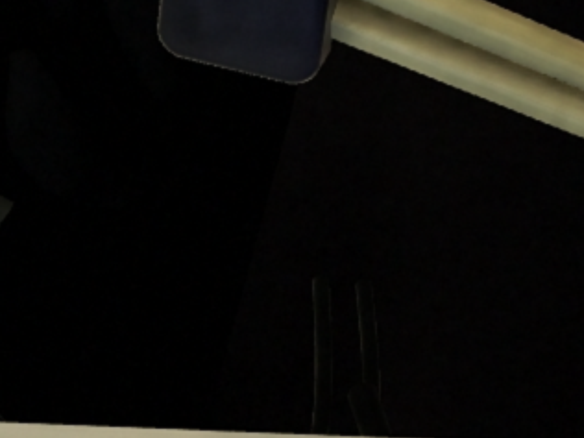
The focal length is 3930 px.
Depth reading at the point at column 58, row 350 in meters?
2.01 m.
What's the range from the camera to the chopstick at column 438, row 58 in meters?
0.50 m.
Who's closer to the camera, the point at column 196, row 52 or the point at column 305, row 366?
The point at column 196, row 52.
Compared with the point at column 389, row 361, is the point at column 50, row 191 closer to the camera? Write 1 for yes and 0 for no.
1
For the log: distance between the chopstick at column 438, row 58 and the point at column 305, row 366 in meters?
1.74 m.
